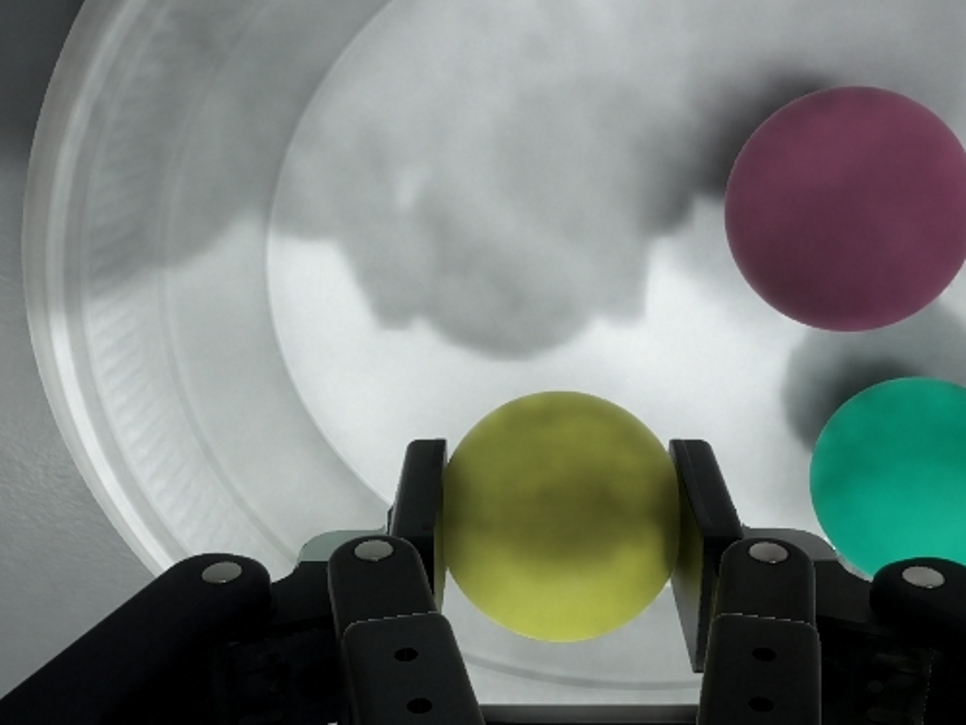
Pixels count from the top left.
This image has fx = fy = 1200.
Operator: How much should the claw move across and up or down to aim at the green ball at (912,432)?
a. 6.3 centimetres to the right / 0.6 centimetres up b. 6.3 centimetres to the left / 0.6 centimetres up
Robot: a
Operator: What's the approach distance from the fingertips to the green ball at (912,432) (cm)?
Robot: 1.2 centimetres
